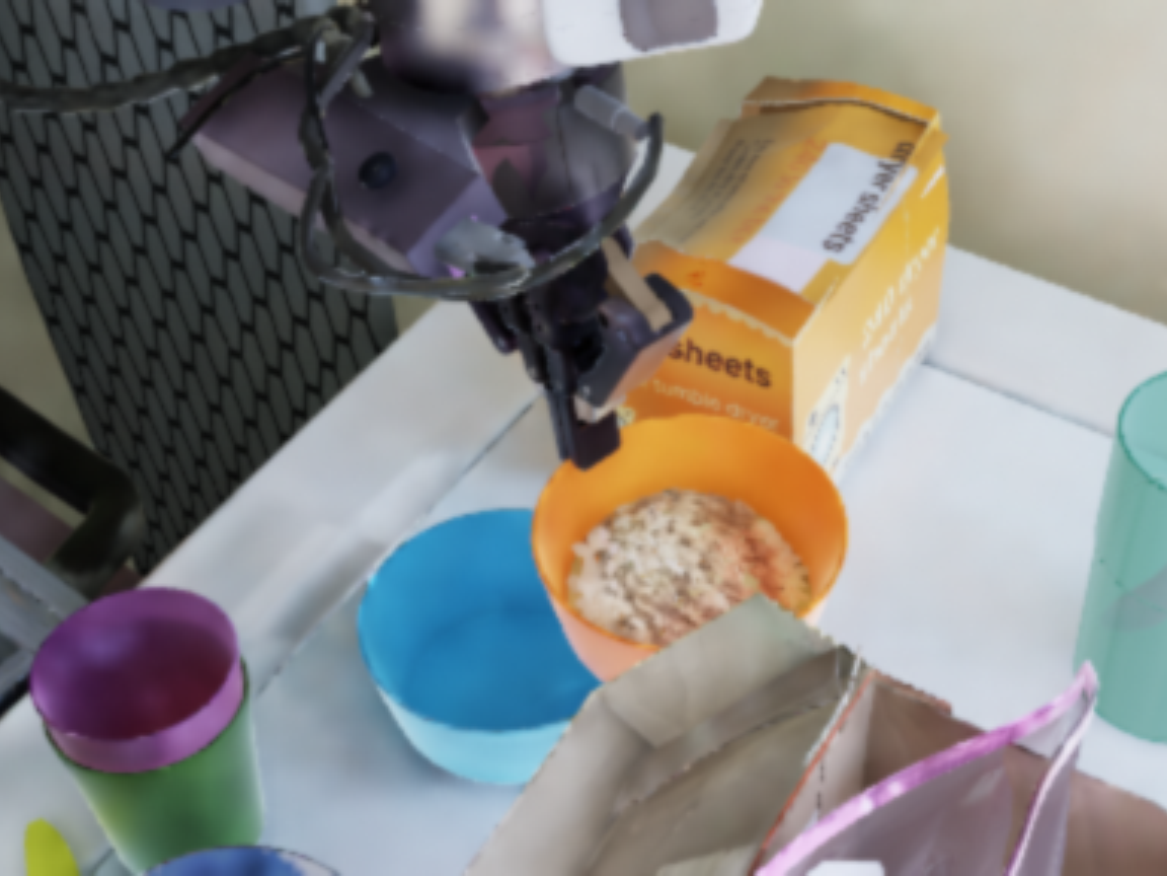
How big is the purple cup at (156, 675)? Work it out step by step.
Physical span ≈ 7.6 cm
Edges: (34, 700), (239, 659)
Span in pixels = √((239 - 34)² + (700 - 659)²) = 209 px
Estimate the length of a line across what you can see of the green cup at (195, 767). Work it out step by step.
Physical span ≈ 6.4 cm
Edges: (88, 804), (255, 747)
Span in pixels = √((255 - 88)² + (804 - 747)²) = 176 px
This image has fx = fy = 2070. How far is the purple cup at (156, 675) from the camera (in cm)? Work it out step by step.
Distance from the camera = focal length · physical span / span in pixels = 2070 · 7.6 / 209 = 75.3 cm
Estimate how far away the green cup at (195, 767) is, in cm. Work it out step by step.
Distance from the camera = focal length · physical span / span in pixels = 2070 · 6.4 / 176 = 75.3 cm
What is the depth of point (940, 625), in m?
0.887
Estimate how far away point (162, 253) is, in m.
1.488
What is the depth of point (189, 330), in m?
1.526
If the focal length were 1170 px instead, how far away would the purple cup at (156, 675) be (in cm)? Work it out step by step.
Distance from the camera = focal length · physical span / span in pixels = 1170 · 7.6 / 209 = 42.5 cm
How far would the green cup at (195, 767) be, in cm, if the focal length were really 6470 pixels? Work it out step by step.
Distance from the camera = focal length · physical span / span in pixels = 6470 · 6.4 / 176 = 235.3 cm
